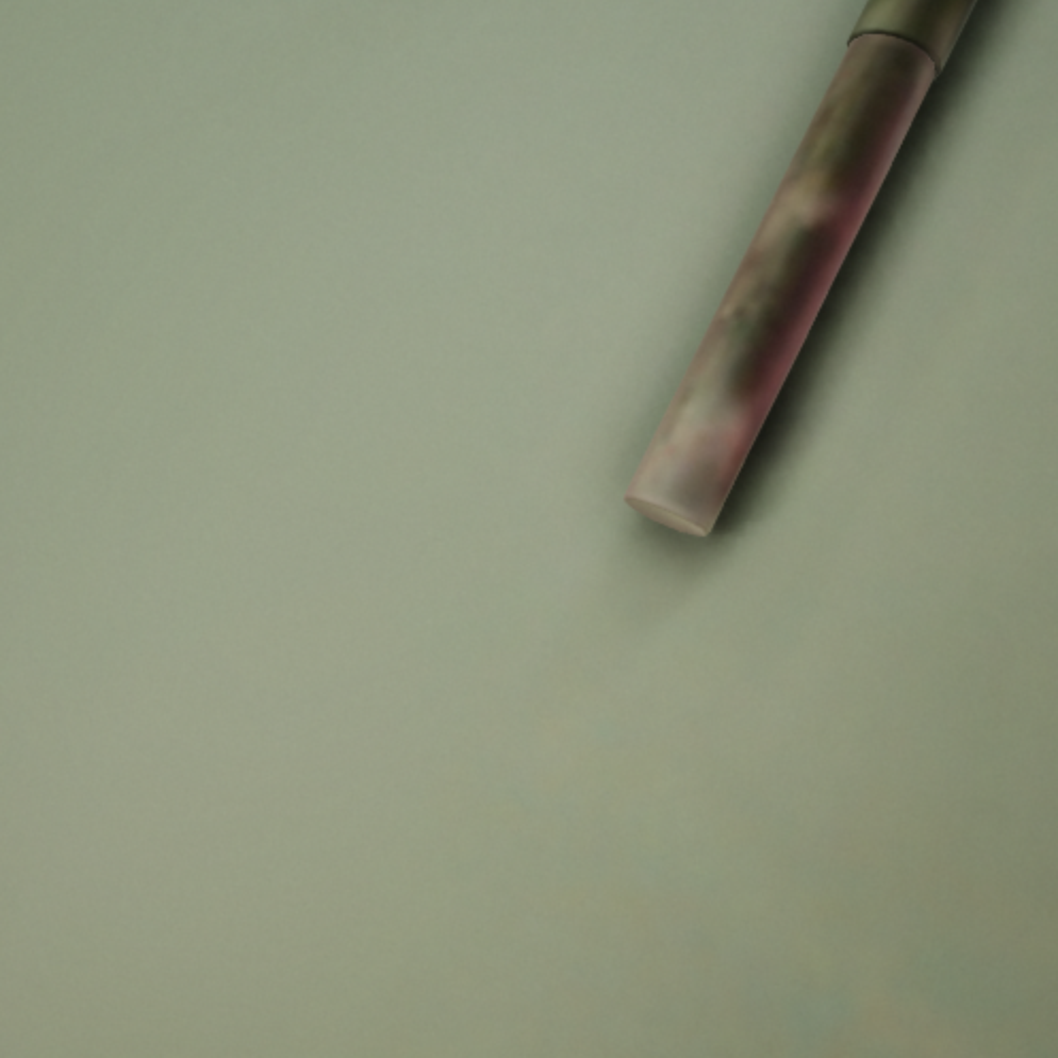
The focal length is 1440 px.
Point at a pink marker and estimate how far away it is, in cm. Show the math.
Position in the image: (850, 139)
Opposite edges: (662, 523), (903, 40)
Span in pixels = √((903 − 662)² + (523 − 40)²) = 540 px
Physical span ≈ 6.9 cm
Distance from the camera = focal length × physical span / span in pixels = 1440 × 6.9 / 540 = 18.4 cm
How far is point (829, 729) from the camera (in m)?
0.18
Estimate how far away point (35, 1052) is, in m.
0.20
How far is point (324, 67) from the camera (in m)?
0.22
